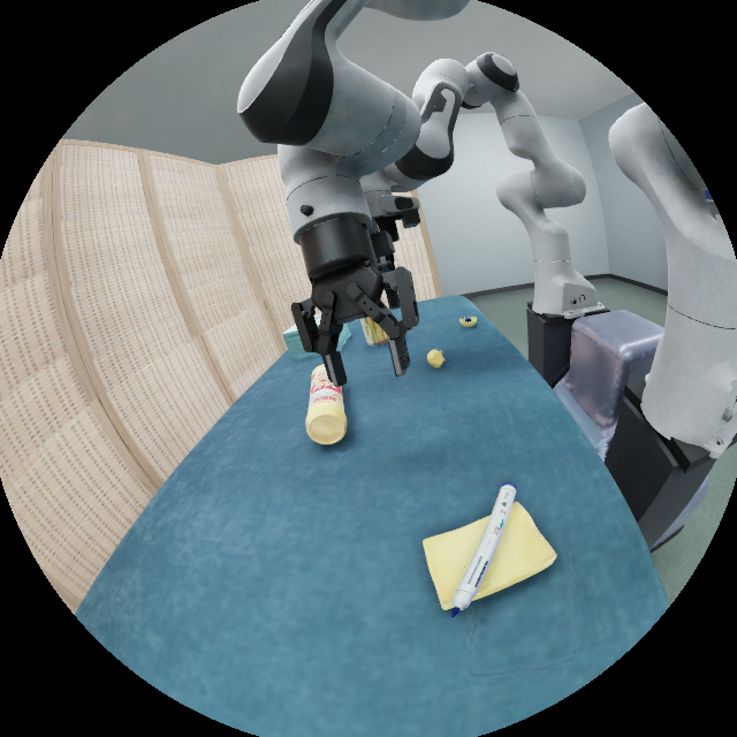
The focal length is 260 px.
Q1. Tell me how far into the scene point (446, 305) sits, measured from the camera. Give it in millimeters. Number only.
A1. 916

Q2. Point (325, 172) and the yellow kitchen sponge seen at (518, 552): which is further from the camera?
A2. point (325, 172)

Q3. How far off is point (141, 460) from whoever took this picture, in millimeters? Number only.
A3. 495

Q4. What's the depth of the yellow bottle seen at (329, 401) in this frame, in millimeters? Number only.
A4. 383

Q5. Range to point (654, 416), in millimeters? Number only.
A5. 182

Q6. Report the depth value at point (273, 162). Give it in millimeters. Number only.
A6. 1077

